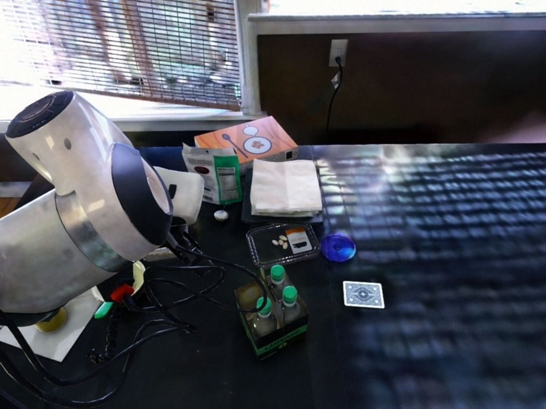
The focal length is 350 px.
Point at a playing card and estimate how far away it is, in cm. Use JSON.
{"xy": [352, 296], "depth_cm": 80.6}
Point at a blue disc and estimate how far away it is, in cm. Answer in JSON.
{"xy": [337, 248], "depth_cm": 89.6}
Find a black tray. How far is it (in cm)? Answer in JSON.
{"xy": [281, 220], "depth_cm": 91.9}
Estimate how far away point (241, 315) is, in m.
0.724
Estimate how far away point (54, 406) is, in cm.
65.4
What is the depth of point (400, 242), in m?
0.916
